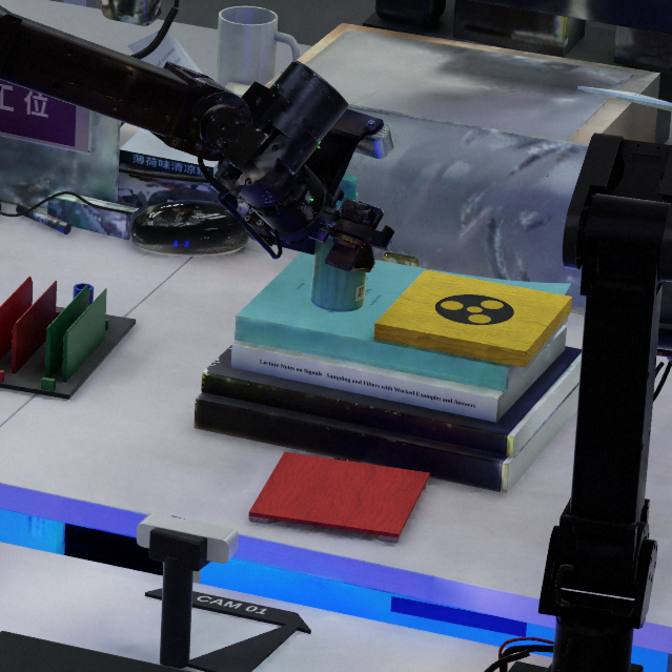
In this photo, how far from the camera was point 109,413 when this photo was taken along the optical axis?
12.725ft

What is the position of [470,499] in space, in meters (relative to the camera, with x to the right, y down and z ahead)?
(0.116, 0.140, 3.755)

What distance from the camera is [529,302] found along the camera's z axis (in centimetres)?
387.2

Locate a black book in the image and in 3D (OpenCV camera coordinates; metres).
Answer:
[246,382], at (-0.079, 0.041, 3.837)

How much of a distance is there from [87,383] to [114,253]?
31.6 centimetres

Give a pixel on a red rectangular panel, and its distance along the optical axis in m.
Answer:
(370, 504), 3.709 m

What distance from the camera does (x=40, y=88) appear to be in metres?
3.492

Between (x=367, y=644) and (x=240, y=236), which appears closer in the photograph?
(x=367, y=644)

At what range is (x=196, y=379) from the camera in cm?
396.0

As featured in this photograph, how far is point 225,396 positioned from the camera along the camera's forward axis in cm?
385.1

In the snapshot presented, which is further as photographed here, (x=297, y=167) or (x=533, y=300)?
(x=533, y=300)

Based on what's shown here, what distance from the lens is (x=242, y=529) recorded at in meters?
3.673

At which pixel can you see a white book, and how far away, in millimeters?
(388, 387), 3812 millimeters

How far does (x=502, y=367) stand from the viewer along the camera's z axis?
377.9 centimetres

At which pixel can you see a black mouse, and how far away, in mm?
(163, 233), 4220 mm

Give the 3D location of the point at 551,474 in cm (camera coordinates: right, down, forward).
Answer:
(18.9, 12.1, 381.0)

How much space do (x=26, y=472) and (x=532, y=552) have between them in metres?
0.446

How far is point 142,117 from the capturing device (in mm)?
3548

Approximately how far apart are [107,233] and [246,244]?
138 millimetres

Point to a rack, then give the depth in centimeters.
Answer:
(47, 336), 390.9 centimeters

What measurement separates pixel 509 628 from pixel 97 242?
0.757 metres

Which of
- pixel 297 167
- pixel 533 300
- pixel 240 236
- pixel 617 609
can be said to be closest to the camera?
pixel 617 609
